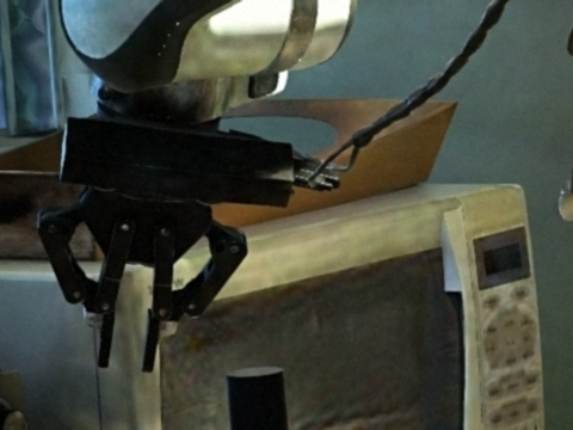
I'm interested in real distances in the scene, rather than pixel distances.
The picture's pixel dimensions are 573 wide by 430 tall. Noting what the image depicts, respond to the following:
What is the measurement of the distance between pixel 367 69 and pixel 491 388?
15.24 inches

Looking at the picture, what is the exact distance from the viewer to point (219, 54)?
174.8 centimetres

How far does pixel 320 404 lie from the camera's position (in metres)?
2.26

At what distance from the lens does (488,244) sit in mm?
2438

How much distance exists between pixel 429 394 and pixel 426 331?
50 millimetres

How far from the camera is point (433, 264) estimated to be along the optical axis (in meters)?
2.39

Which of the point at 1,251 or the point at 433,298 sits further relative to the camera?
the point at 433,298

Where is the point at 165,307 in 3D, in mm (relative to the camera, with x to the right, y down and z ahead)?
(-77, 59, 1943)

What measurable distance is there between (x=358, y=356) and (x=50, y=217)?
44.2 centimetres

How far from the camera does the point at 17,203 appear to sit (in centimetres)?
216.7

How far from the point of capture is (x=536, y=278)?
263.4 centimetres

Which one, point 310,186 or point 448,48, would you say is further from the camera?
point 448,48

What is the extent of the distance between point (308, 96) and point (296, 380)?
0.55 meters

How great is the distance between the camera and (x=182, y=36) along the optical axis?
67.35 inches

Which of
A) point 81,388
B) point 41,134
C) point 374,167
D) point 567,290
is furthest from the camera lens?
point 41,134

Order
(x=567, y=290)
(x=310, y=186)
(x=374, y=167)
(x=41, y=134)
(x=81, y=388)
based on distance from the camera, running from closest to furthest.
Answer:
1. (x=310, y=186)
2. (x=81, y=388)
3. (x=374, y=167)
4. (x=567, y=290)
5. (x=41, y=134)

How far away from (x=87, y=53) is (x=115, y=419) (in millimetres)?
427

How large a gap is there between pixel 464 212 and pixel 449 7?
0.949ft

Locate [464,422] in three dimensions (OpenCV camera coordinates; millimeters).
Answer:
(140, 162, 2384)

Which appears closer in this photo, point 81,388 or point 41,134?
point 81,388

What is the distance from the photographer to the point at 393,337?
233.9 cm

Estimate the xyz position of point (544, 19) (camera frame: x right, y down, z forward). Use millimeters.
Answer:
(220, -166, 2593)

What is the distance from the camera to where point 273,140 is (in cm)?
276.9
